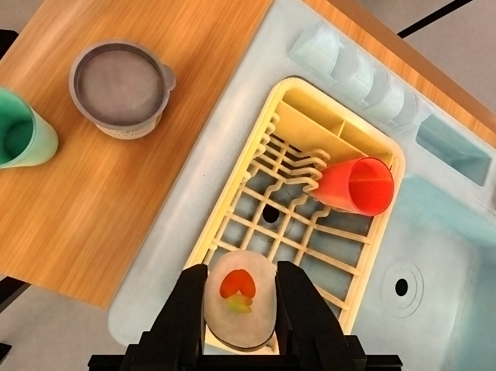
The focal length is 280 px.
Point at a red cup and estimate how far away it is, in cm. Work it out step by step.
Position in the image: (347, 178)
Edges: (348, 210), (363, 157)
Size in the image = sqrt((363 - 348)^2 + (210 - 157)^2) = 55 px
True size ≈ 4.0 cm
Depth = focal length * true size / size in the image = 280 * 4.0 / 55 = 20.4 cm
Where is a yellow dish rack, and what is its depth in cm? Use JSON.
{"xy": [299, 107], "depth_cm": 22.3}
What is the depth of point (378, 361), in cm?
9.0
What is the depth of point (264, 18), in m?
0.206
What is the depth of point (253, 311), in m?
0.109
